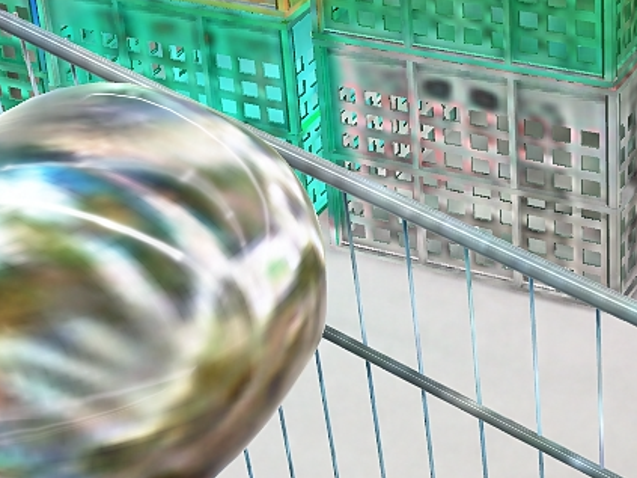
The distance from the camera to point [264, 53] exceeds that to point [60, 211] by 1.44 m.
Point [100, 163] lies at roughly 0.59 m from the camera.
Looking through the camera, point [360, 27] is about 1.91 m away.
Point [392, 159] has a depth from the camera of 1.97 m.
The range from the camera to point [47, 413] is 0.56 m.
